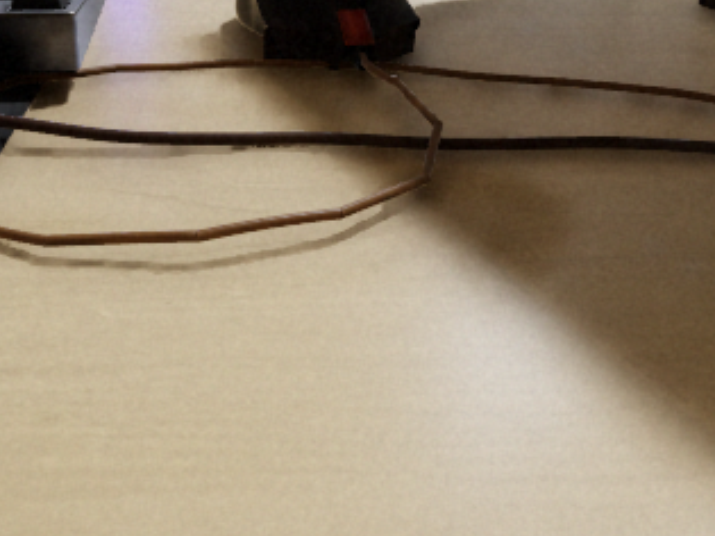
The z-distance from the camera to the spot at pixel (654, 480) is 191 millimetres.
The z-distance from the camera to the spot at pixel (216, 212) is 287 millimetres.
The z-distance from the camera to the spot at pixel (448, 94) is 389 millimetres.
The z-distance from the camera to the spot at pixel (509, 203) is 301 millimetres.
